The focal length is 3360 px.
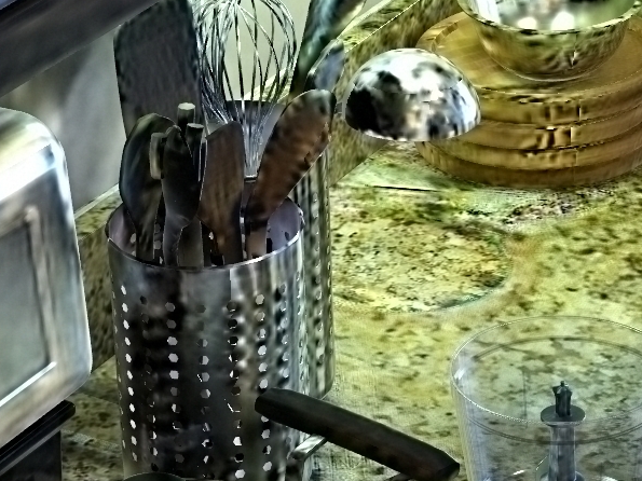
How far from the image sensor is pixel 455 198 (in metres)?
2.478

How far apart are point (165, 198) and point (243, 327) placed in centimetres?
11.9

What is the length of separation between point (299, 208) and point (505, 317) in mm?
295

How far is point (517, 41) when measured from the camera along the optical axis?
8.004 feet

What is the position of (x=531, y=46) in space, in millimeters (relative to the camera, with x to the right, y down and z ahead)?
(153, -140, 2438)

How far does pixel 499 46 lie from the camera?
2456mm

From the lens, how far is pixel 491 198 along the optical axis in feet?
8.124

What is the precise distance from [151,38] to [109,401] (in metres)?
0.299

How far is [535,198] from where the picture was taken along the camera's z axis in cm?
247.4

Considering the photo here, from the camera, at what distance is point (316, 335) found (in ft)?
7.166

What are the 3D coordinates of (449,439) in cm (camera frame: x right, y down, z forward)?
(8.3, 12.8, 216.7)

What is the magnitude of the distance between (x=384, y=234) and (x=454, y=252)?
0.059 metres

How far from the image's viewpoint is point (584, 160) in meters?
2.467

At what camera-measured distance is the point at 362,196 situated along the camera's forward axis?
2487mm
